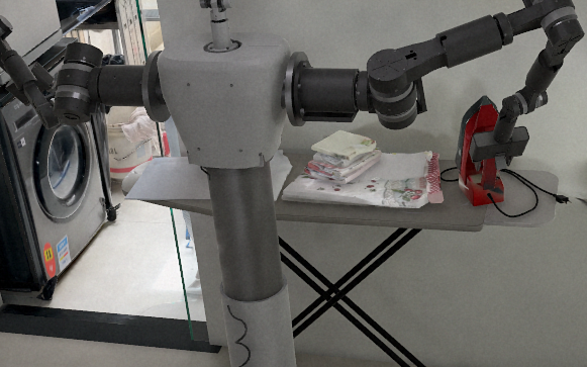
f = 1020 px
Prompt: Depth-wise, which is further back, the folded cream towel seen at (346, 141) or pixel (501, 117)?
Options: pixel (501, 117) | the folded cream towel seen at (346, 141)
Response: the folded cream towel seen at (346, 141)

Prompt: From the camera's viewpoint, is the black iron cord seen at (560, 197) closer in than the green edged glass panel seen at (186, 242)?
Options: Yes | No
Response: Yes

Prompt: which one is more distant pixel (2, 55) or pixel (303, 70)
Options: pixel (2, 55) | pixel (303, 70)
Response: pixel (2, 55)

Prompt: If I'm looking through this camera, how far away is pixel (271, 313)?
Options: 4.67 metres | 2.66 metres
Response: 2.66 metres

